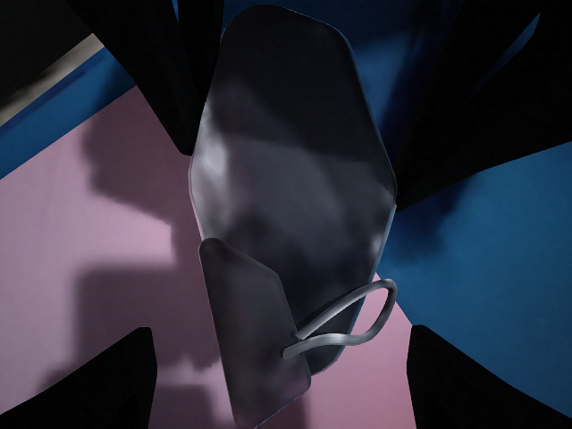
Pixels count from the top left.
Q1. How much up or down, in tool terms, separates the jaws' aim from pixel column 336, row 394 (meters)? Round it.
A1. Just 0.10 m down.

Q2. Looking through the gripper camera, what's the vertical distance between the gripper's aim line and pixel column 23, row 357 (meters)? Round it.
A2. Estimate: 0.08 m down.

Q3. Are the gripper fingertips closer than 0.2 m to pixel column 22, row 342?
A3. yes

Q4. Report the distance pixel column 336, row 394 lies ahead of the fingertips along the gripper's heading. Report lengths in meters. Round it.
A4. It's 0.08 m.

